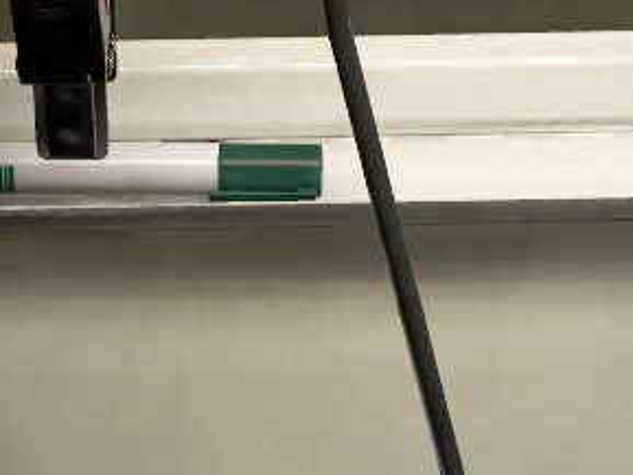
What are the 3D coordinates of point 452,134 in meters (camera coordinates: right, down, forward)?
(0.045, -0.034, 1.793)

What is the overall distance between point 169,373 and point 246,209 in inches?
17.67

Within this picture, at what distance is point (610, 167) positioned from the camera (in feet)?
5.801

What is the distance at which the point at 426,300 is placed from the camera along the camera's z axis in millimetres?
2152

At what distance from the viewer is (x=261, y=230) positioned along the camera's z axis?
2137 millimetres

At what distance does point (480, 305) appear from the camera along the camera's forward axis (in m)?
2.154

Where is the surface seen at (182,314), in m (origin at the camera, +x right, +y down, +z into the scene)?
(-0.053, 0.031, 2.152)

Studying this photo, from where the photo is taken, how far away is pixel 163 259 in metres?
2.142

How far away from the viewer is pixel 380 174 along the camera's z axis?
1.072m

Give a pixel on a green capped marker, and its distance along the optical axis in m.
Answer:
(160, 169), 1.741 m

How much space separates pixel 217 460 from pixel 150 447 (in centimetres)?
2.8

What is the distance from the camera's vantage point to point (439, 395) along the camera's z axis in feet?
3.566

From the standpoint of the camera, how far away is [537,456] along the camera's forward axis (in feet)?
7.166
